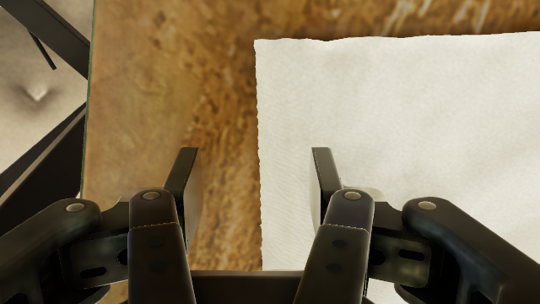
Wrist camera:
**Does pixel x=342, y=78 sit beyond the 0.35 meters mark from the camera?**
no

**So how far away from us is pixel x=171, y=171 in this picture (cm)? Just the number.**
15.9

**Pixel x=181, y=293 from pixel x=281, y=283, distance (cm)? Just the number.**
2.3

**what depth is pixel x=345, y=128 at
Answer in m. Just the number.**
0.191

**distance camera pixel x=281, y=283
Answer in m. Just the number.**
0.107

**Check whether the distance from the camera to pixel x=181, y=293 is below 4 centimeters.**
no

